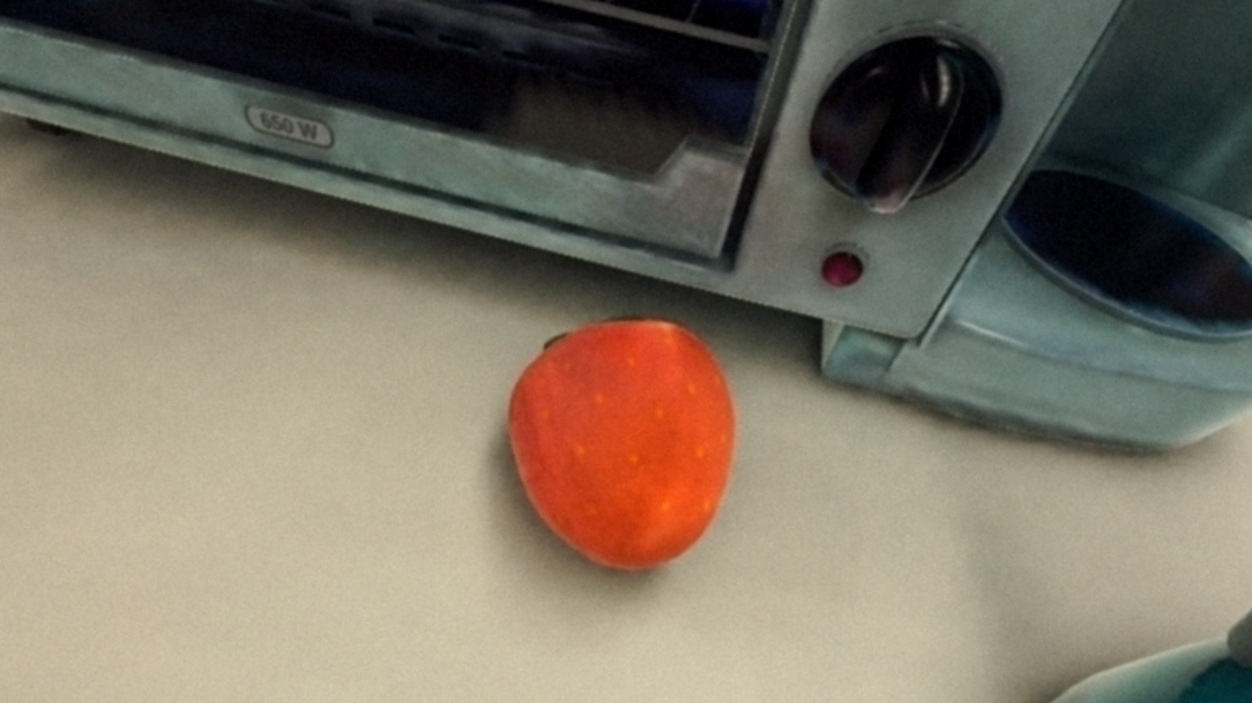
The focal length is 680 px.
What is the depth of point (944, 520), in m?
0.182
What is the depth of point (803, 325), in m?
0.231
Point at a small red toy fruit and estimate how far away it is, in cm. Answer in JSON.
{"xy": [634, 500], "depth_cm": 12.4}
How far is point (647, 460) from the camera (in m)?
0.126
